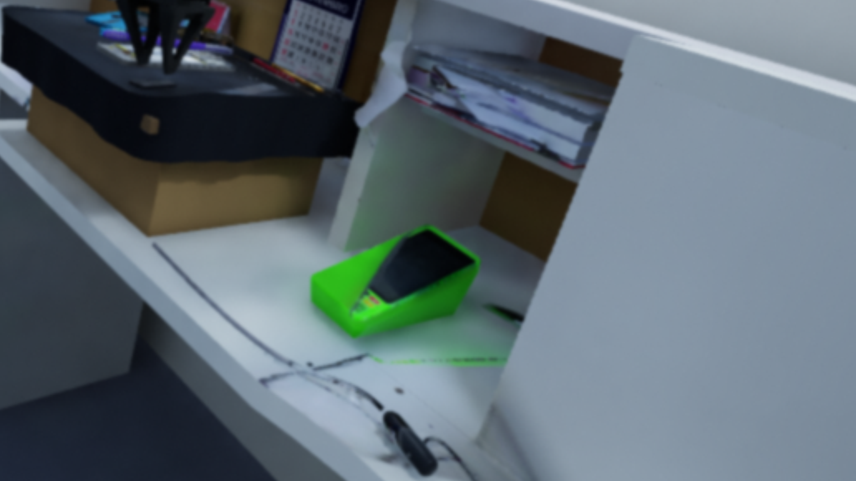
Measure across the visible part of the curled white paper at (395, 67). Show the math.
True size ≈ 10.1 cm
Edges: (372, 120), (411, 34)
Apparent size = √((411 − 372)² + (120 − 34)²) = 94 px
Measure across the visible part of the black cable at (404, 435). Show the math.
True size ≈ 5.8 cm
Edges: (385, 412), (433, 472)
Apparent size = √((433 − 385)² + (472 − 412)²) = 77 px
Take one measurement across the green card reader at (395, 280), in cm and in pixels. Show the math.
True size ≈ 8.9 cm
Edges: (379, 245), (414, 323)
Apparent size = √((414 − 379)² + (323 − 245)²) = 85 px
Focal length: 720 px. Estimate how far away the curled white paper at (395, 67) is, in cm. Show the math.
Depth = focal length × true size / apparent size = 720 × 10.1 / 94 = 77.4 cm
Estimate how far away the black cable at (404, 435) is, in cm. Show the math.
Depth = focal length × true size / apparent size = 720 × 5.8 / 77 = 54.2 cm
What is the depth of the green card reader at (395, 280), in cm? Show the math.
Depth = focal length × true size / apparent size = 720 × 8.9 / 85 = 75.4 cm
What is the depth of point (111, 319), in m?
1.604
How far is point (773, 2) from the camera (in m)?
0.847
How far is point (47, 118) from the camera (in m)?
0.906
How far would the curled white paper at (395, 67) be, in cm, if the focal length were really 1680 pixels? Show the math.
Depth = focal length × true size / apparent size = 1680 × 10.1 / 94 = 180.5 cm
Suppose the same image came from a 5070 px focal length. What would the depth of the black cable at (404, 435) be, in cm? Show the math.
Depth = focal length × true size / apparent size = 5070 × 5.8 / 77 = 381.9 cm
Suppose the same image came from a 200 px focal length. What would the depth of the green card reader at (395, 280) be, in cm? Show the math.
Depth = focal length × true size / apparent size = 200 × 8.9 / 85 = 20.9 cm
